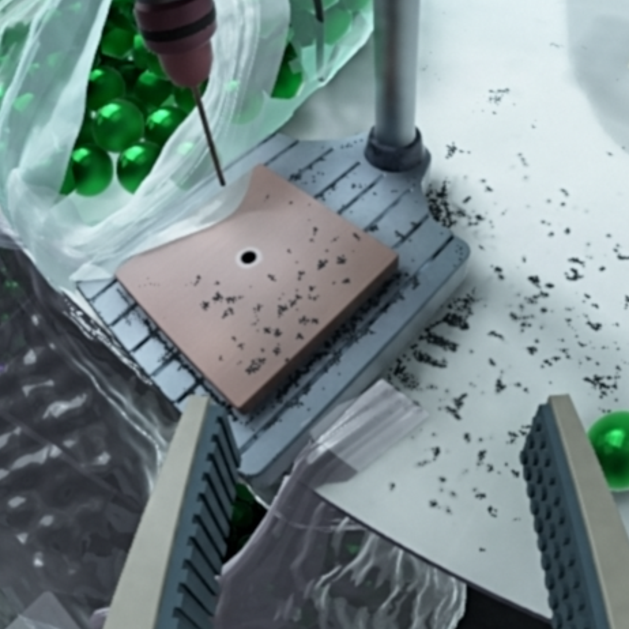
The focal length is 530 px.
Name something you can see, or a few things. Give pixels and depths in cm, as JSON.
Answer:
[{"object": "brown plate", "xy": [245, 302], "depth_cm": 25.8}, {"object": "green bauble", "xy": [115, 135], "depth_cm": 32.4}]

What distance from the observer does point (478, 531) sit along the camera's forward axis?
22.0 cm

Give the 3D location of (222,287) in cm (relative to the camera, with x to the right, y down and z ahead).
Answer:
(-4.6, -1.3, 26.4)

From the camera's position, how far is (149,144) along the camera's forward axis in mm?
327

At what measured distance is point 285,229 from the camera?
27.9cm

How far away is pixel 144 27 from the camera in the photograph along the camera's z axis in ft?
0.48

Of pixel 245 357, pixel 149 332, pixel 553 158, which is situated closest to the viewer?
pixel 245 357

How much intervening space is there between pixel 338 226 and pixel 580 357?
0.15 metres

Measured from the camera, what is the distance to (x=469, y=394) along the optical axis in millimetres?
256

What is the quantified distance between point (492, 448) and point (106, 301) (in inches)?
8.45

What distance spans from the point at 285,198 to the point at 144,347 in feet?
0.37

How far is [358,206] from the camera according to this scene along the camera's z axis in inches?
11.71

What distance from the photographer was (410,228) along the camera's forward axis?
28.5 cm

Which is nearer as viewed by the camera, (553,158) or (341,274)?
(341,274)

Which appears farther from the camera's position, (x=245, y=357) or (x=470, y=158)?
(x=470, y=158)

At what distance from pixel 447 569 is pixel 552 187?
247mm

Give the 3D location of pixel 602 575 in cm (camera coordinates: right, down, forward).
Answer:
(4.1, 4.2, 6.6)

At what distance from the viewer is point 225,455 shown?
9.9 cm
